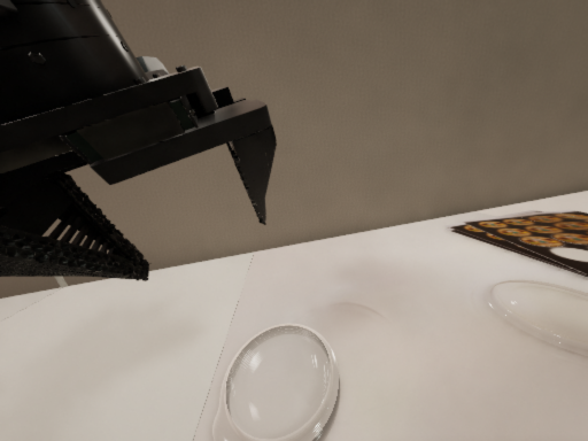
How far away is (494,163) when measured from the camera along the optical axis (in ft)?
2.149

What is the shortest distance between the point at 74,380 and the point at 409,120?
0.992 m

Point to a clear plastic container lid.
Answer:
(567, 315)

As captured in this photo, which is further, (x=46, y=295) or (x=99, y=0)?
(x=46, y=295)

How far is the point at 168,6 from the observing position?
482mm

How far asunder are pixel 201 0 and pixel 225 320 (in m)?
0.800

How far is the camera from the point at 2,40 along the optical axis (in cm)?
4.8

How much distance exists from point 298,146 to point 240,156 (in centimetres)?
55.4

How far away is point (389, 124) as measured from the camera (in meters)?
0.596

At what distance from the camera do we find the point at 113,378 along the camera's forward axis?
0.295 meters

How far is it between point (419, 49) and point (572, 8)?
0.469m

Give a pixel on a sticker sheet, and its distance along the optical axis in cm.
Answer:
(546, 221), 52.9 cm

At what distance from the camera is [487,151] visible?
64.1cm

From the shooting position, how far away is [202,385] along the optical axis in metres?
0.262

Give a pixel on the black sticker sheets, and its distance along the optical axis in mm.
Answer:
(459, 226), 587 mm

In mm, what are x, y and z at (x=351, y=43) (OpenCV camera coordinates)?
(168, -514, 530)

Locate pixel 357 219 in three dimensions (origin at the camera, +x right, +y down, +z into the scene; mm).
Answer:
(236, -2, 677)

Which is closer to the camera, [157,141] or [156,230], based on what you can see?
[157,141]

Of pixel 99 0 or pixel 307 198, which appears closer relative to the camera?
pixel 99 0

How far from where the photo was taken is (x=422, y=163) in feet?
2.092
